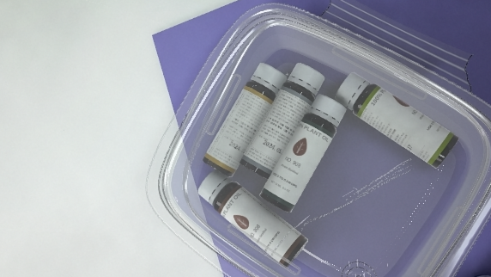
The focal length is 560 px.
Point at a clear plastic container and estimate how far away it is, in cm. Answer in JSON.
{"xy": [384, 147], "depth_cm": 31.0}
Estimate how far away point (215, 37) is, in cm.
40.7
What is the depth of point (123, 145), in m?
0.418
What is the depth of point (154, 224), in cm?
40.5
